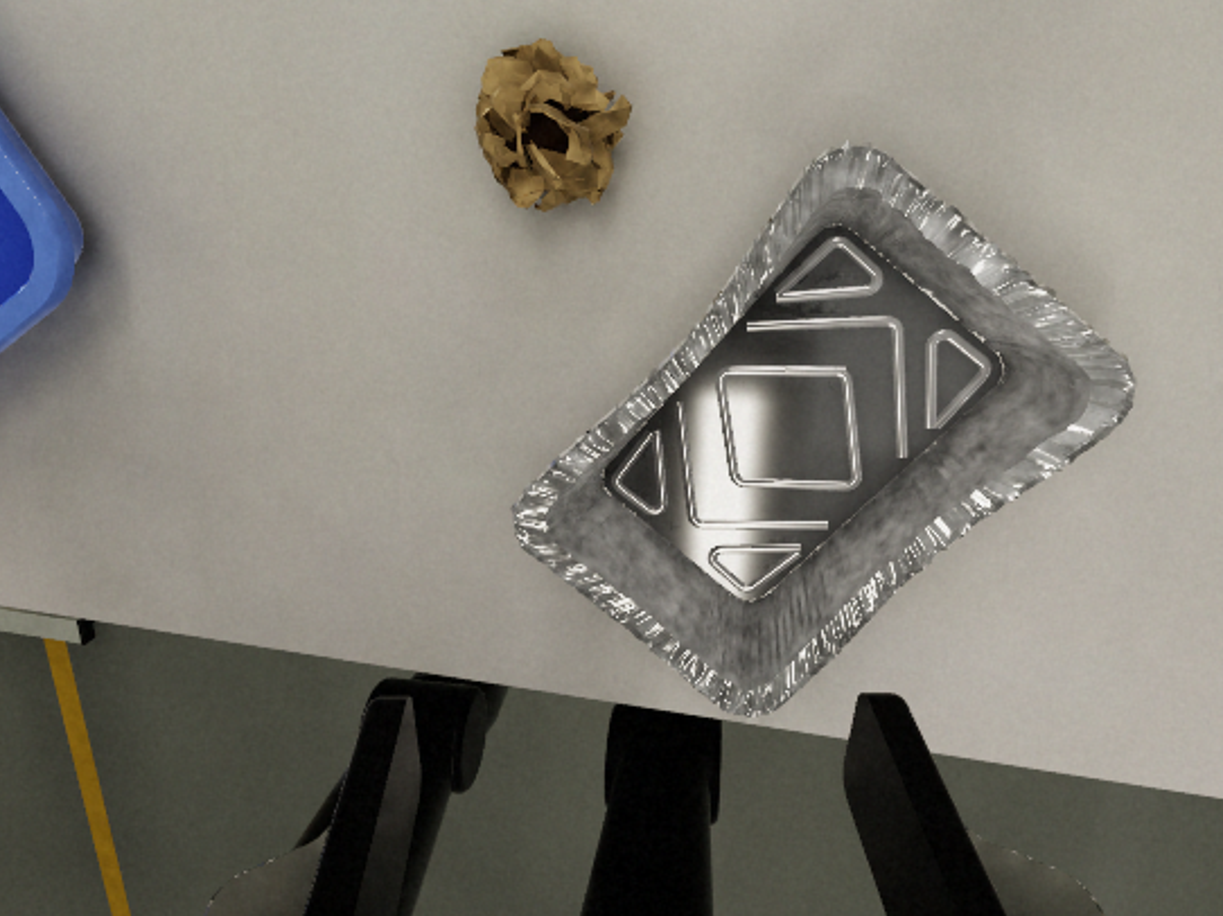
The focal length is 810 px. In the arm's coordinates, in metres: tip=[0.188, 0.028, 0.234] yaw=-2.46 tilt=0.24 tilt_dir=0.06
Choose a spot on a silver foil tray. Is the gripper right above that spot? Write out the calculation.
Silver foil tray: at (908, 323)
Going straight down, the gripper lands at: (701, 359)
Gap right in the image ≈ 0.088 m
Gap up in the image ≈ 0.013 m
Image right, in the arm's axes = (cos(yaw), sin(yaw)) = (cos(-2.46), sin(-2.46)) = (-0.777, -0.630)
Image up, in the arm's axes = (-sin(yaw), cos(yaw)) = (0.630, -0.777)
Move = gap right * image right + gap up * image up = 0.088 * (-0.777, -0.630) + 0.013 * (0.630, -0.777) = (-0.060, -0.066) m
New position = tip + move = (0.188, 0.028) + (-0.060, -0.066) = (0.128, -0.038) m
Length of the move = sqrt((-0.060)^2 + (-0.066)^2) = 0.089 m
Lined up (within 0.02 m)? 0.089 >= 0.02, so no
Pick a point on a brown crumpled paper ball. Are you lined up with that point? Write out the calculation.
Brown crumpled paper ball: at (558, 111)
Going straight down, the gripper lands at: (701, 359)
Gap right in the image ≈ -0.059 m
Gap up in the image ≈ 0.100 m
Image right, in the arm's axes = (cos(yaw), sin(yaw)) = (cos(-2.46), sin(-2.46)) = (-0.777, -0.630)
Image up, in the arm's axes = (-sin(yaw), cos(yaw)) = (0.630, -0.777)
Move = gap right * image right + gap up * image up = -0.059 * (-0.777, -0.630) + 0.100 * (0.630, -0.777) = (0.109, -0.041) m
New position = tip + move = (0.188, 0.028) + (0.109, -0.041) = (0.297, -0.013) m
Length of the move = sqrt(0.109^2 + (-0.041)^2) = 0.116 m
Lined up (within 0.02 m)? 0.116 >= 0.02, so no
